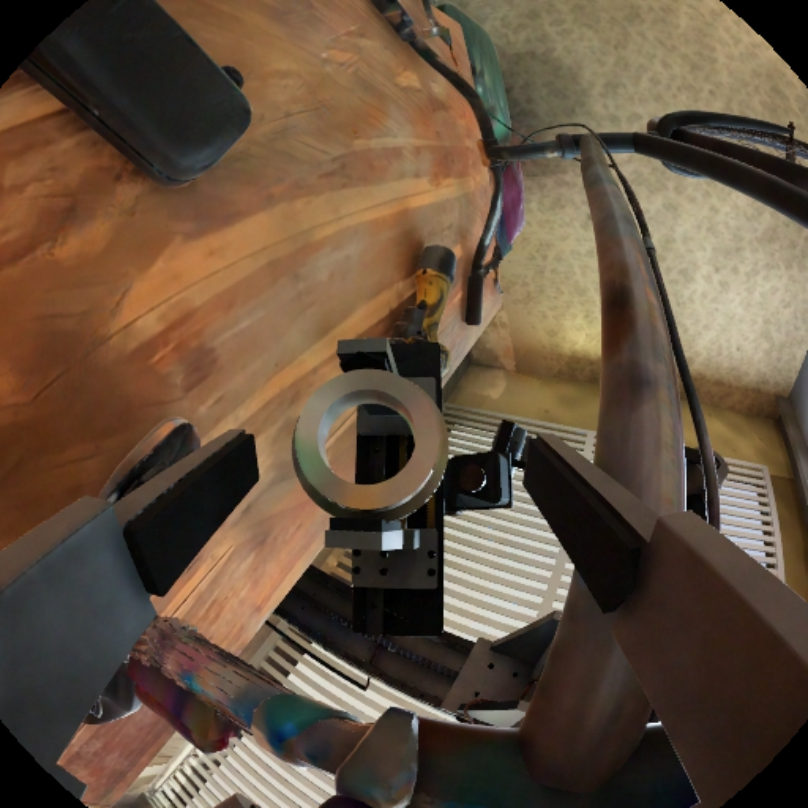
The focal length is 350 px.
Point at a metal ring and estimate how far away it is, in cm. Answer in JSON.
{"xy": [311, 453], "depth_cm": 7.9}
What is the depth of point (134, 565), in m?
0.037
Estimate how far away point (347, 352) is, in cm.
9.0
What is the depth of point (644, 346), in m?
0.105
